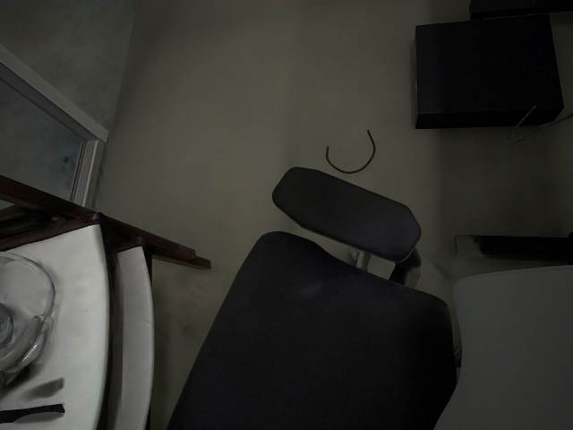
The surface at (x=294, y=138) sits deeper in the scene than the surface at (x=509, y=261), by 0.9 feet.
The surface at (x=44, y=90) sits 4.1 feet from the camera.
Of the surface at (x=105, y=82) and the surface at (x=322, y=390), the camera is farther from the surface at (x=105, y=82).
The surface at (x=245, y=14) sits 5.4 feet from the camera.
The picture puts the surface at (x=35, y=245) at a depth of 2.4 feet.
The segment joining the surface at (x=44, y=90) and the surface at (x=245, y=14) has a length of 2.8 feet.
